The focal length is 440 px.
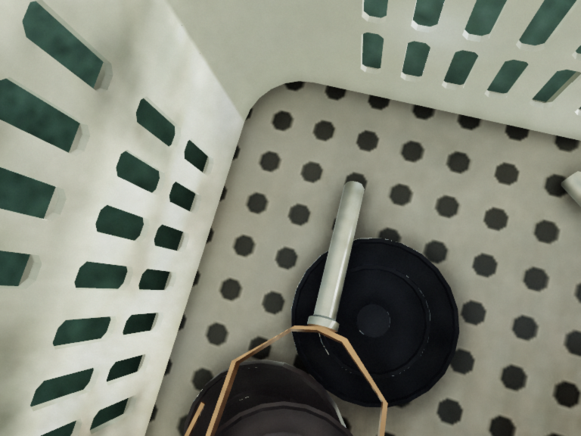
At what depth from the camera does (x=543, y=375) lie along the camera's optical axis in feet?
0.561

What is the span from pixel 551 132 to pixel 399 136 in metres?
0.062

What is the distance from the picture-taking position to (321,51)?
17.4 cm

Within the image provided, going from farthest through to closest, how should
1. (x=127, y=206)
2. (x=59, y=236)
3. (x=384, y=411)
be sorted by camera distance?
(x=384, y=411)
(x=127, y=206)
(x=59, y=236)

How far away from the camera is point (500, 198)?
0.602ft

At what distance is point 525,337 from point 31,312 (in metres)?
0.172

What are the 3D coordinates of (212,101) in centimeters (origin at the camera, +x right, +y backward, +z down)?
(-2.9, -16.6, -4.4)

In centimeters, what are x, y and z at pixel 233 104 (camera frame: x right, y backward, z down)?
(-2.4, -18.6, -4.8)

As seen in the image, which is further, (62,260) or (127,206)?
(127,206)

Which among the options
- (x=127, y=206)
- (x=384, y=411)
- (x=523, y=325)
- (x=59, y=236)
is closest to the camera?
(x=59, y=236)

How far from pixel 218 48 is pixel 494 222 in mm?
130

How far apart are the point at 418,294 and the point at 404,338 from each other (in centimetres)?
1.9

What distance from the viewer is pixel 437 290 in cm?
17.7

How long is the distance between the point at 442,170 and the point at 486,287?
52 mm

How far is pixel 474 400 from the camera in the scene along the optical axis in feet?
0.567

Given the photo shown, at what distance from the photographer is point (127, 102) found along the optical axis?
117 millimetres

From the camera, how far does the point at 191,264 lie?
18.8 centimetres

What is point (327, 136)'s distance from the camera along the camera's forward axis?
0.198 meters

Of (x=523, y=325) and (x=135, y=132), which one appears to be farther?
(x=523, y=325)

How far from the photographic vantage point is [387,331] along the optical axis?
6.97 inches

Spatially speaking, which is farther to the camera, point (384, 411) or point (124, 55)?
point (384, 411)

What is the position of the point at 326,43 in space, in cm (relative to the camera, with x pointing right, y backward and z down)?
(1.4, -16.7, -6.7)

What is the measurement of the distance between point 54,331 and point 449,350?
0.456ft
